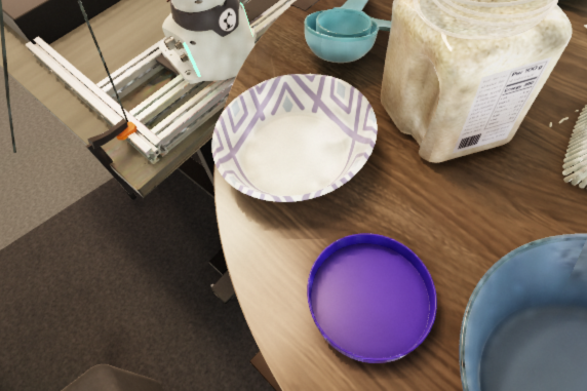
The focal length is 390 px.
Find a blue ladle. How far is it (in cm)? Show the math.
Location: (333, 48)
Opposite edges: (304, 33), (374, 42)
Apparent span = √((374 - 304)² + (42 - 33)²) = 71 px
Physical span ≈ 7.5 cm
Depth = focal length · physical span / apparent span = 390 · 7.5 / 71 = 41.2 cm
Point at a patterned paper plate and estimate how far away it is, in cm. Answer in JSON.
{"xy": [290, 116], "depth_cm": 41.0}
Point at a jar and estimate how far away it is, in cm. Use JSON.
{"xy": [404, 107], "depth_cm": 35.2}
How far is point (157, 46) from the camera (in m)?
0.846
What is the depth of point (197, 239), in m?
1.554
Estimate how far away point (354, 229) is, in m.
0.330
